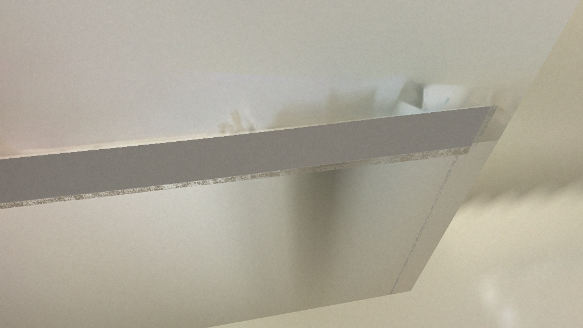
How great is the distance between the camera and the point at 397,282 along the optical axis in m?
1.114

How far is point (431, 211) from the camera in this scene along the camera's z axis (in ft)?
2.681

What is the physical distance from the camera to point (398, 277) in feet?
3.554

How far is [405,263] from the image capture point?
39.83 inches

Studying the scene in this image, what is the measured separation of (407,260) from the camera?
1.000m
